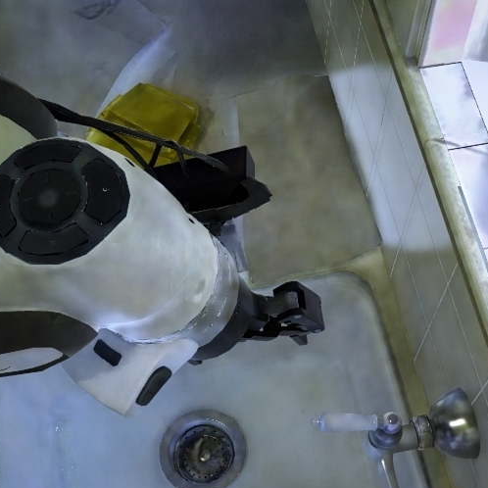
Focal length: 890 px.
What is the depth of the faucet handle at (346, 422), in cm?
82.2
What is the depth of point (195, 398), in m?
1.198
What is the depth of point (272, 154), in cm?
115.4
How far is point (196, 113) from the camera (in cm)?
116.2
